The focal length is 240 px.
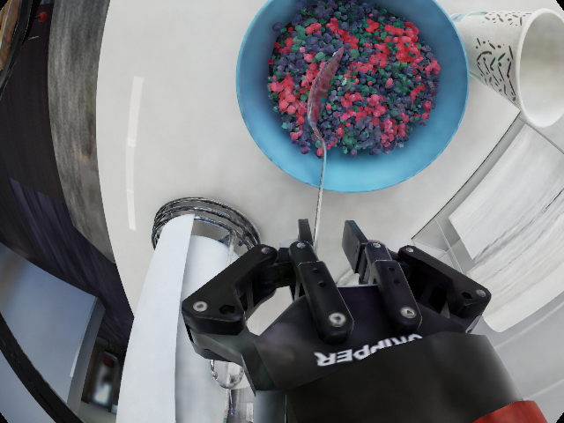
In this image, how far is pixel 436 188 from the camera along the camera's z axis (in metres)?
0.273

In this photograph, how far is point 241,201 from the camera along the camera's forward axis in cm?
29.6

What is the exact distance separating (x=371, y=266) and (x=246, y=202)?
0.213 metres

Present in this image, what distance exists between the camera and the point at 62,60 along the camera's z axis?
72.7 cm

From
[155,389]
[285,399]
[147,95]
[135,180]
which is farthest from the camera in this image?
[135,180]

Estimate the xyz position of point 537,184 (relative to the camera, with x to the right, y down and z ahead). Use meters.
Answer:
(0.309, -0.033, 0.168)

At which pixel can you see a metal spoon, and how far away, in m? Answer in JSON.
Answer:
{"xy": [317, 89], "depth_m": 0.165}

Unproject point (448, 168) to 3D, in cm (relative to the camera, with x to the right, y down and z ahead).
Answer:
(21.5, -5.5, 25.1)

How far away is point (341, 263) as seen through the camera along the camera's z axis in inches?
15.15

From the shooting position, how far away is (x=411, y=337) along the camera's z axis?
6.4 centimetres

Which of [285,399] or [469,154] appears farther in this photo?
[469,154]

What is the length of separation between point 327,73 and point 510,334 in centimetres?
42.3

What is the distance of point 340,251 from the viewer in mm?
363

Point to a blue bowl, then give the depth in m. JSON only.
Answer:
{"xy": [427, 137], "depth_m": 0.177}

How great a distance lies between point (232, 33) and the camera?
0.164m

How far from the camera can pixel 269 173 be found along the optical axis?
0.876 feet

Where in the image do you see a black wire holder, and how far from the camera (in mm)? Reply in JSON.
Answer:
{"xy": [228, 236], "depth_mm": 285}

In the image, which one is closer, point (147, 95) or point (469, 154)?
point (147, 95)

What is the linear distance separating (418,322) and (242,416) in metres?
1.531

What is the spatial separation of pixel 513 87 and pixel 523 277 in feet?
0.655
